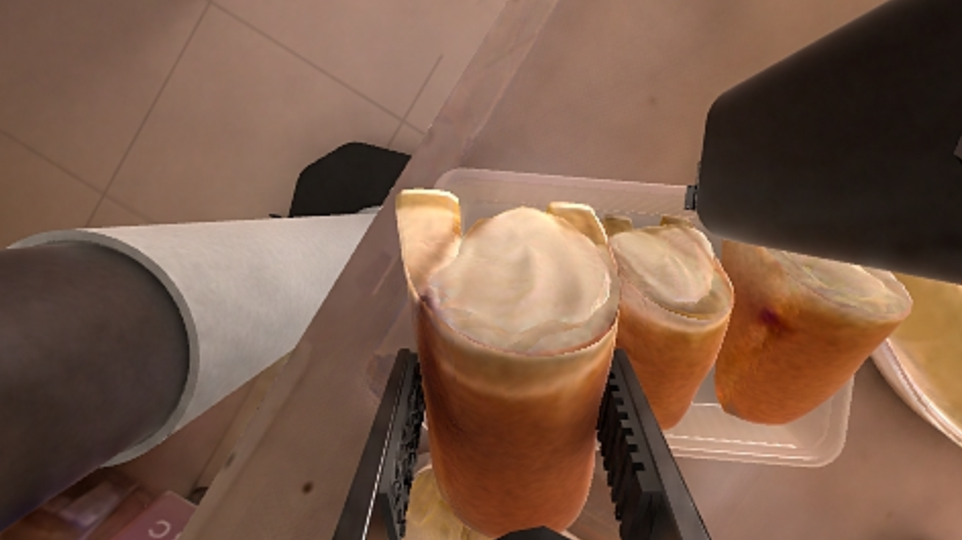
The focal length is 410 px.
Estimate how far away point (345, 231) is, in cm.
67.4
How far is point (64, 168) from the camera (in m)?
1.125
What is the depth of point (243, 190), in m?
1.127
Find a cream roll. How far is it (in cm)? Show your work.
Position in the image: (471, 294)
Endpoints: (419, 370), (615, 342)
Apparent span = √((615 − 419)² + (370 − 342)²) = 198 px
True span ≈ 5.0 cm
Distance = focal length × true span / apparent span = 410 × 5.0 / 198 = 10.4 cm
